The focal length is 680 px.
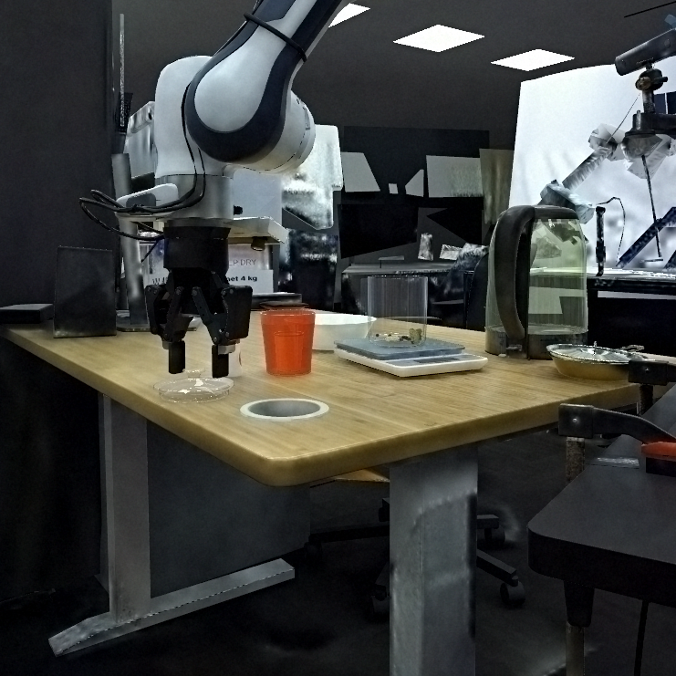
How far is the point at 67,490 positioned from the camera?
1.76m

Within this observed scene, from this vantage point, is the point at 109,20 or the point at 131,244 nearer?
the point at 131,244

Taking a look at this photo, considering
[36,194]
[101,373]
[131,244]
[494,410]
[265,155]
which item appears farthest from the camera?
[36,194]

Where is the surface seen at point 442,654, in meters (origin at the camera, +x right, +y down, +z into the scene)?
(0.111, 0.340, 0.760)

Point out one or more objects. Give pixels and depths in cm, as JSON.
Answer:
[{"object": "black box", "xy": [78, 298], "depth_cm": 128.2}, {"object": "clear cup", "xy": [409, 326], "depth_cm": 97.2}, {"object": "black chair", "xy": [369, 532], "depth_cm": 199.0}, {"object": "metal pot lid", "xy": [568, 349], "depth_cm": 92.6}, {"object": "glass kettle", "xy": [526, 288], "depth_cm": 101.7}, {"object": "kitchen scale", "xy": [454, 359], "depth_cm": 93.1}]

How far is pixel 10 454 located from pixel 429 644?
130.4 centimetres

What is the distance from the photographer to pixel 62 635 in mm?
1604

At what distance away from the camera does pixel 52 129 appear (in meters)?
1.64

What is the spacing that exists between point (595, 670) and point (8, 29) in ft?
6.47

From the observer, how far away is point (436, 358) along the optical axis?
947mm

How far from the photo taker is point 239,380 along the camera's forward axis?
2.877 ft

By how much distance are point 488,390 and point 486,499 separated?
1.80 m

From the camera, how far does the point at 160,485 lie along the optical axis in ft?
5.83

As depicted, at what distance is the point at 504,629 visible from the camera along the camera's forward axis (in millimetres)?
1687

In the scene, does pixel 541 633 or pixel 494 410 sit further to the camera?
pixel 541 633

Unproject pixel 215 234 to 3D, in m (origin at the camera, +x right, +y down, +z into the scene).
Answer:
(-0.136, -0.116, 0.742)

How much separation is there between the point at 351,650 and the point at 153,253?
1.10m

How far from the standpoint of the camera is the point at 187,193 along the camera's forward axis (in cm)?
70.5
